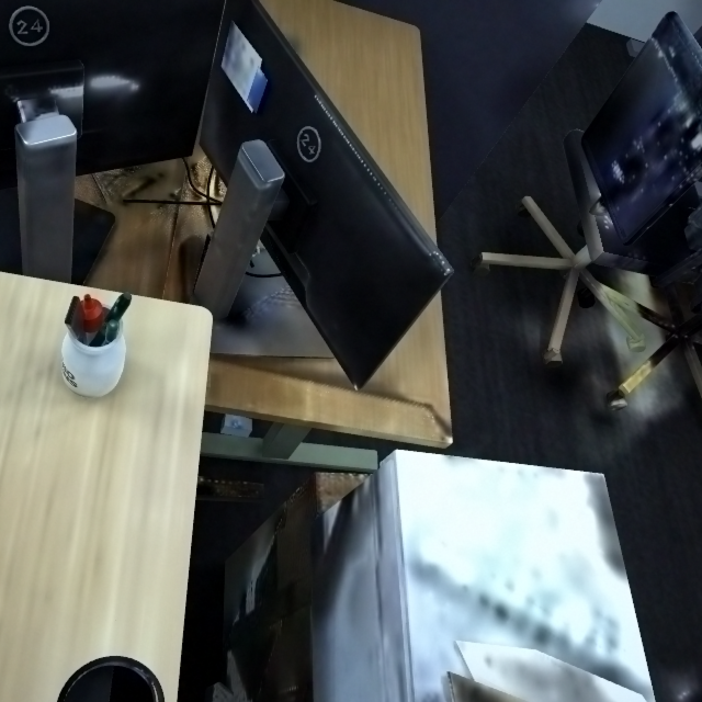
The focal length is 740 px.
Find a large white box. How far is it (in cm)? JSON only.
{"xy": [547, 581], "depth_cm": 94.6}
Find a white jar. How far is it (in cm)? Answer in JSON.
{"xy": [85, 377], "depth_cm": 76.0}
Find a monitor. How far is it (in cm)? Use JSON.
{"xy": [293, 180], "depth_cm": 100.6}
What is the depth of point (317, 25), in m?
1.679
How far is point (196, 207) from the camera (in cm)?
132.2
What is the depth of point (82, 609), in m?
0.705
